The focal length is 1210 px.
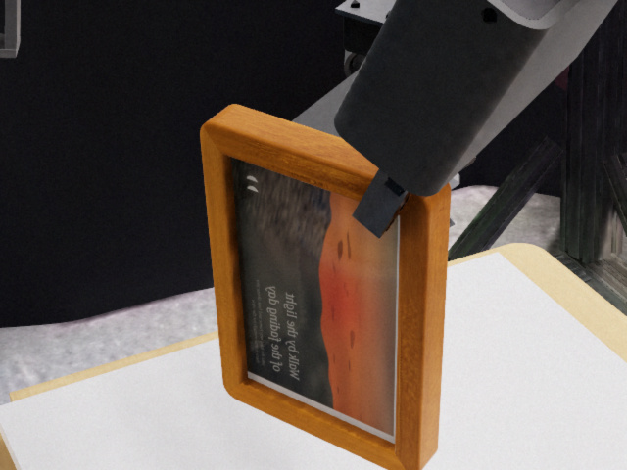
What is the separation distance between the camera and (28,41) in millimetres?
1784

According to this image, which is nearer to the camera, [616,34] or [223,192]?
[223,192]

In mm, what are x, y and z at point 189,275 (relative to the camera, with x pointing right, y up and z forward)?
(-217, -71, 2121)

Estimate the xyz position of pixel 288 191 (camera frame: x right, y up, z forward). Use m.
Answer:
(-0.011, 0.020, 0.550)

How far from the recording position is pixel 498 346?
1.078 metres

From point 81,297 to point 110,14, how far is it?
0.504m

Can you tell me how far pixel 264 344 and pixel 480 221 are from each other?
4.779ft

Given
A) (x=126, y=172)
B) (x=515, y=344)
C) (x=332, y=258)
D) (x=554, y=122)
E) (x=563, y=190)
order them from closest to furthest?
(x=332, y=258), (x=515, y=344), (x=126, y=172), (x=563, y=190), (x=554, y=122)

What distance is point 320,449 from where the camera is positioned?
0.966m

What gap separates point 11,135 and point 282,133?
1399 mm

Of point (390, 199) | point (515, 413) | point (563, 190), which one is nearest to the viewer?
point (390, 199)

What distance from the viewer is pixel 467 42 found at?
0.376 m

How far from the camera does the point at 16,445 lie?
3.179 feet

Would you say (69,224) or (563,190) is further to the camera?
(563,190)

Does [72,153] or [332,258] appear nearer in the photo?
[332,258]

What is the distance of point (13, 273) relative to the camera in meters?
1.995

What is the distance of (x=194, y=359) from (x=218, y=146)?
53.1 centimetres

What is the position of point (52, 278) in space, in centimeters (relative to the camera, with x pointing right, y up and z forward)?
(-43.5, -7.3, 201.9)

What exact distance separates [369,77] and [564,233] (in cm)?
185.6

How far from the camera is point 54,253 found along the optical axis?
1994 mm

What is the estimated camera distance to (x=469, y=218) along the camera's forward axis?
2352mm

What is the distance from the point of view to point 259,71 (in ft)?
6.449

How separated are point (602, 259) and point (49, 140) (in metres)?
1.012
